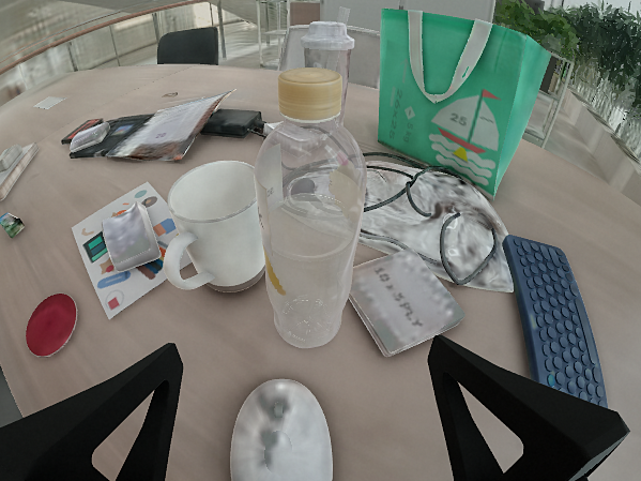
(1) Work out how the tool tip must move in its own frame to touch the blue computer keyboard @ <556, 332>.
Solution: 285 mm right, 109 mm down and 96 mm forward
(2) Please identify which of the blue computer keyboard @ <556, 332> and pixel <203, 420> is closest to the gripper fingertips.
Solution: pixel <203, 420>
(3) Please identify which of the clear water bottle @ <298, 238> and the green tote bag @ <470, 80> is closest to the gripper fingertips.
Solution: clear water bottle
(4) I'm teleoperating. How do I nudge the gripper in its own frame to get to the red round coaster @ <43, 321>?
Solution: 319 mm left, 116 mm down and 125 mm forward
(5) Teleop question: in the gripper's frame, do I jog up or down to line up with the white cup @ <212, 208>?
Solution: down
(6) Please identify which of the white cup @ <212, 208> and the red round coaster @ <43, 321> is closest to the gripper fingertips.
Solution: white cup
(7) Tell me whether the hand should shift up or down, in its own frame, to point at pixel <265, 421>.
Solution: down
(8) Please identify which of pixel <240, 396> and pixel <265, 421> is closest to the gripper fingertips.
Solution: pixel <265, 421>
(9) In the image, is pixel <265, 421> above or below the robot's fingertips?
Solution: below
